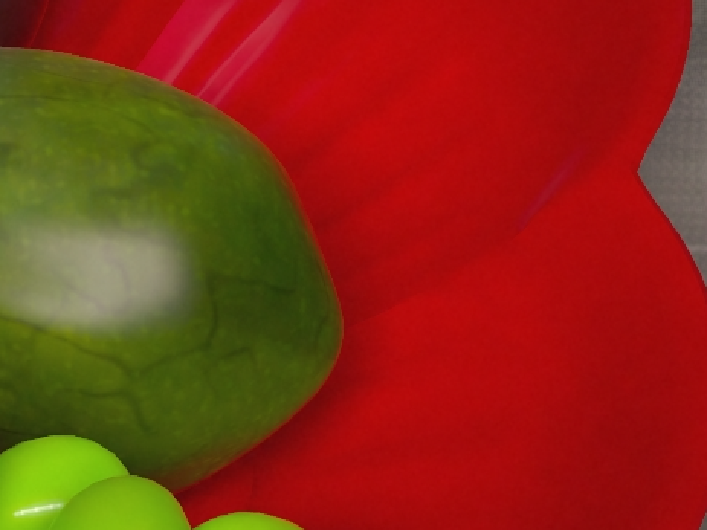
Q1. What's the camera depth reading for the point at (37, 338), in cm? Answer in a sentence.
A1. The camera is 40.7 cm from the point at (37, 338).

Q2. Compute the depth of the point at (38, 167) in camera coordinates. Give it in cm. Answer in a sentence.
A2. I'd say 41.1 cm.

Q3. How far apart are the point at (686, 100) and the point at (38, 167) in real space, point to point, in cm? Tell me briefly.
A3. Just about 12.0 cm.

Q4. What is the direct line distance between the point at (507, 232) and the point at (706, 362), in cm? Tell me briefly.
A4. Looks like 4.2 cm.

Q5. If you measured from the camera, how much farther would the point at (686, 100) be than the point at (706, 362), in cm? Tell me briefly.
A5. Something like 9.0 cm.

